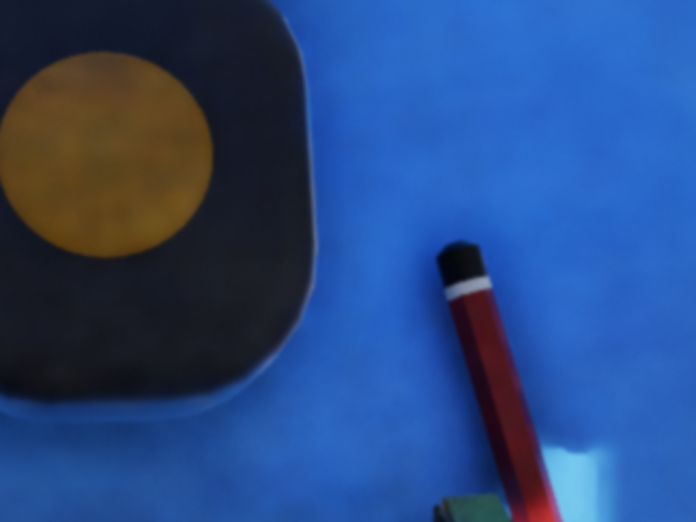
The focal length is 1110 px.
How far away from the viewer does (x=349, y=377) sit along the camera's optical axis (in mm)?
185

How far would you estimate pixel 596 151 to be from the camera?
20.1cm

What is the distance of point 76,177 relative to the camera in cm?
14.7

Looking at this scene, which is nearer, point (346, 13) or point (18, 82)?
point (18, 82)

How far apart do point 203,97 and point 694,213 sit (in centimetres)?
9.3

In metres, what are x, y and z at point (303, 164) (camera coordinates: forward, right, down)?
(0.158, -0.006, -0.014)

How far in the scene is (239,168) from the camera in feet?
0.50

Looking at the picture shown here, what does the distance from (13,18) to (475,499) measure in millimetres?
91

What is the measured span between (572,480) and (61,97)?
0.10m

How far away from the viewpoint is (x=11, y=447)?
171 millimetres

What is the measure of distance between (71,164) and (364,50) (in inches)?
2.75

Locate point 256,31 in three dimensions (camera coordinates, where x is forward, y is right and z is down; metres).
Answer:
(0.159, -0.013, -0.033)

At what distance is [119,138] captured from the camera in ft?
0.49

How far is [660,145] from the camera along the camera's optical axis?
20.3cm

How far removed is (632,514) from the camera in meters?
0.19
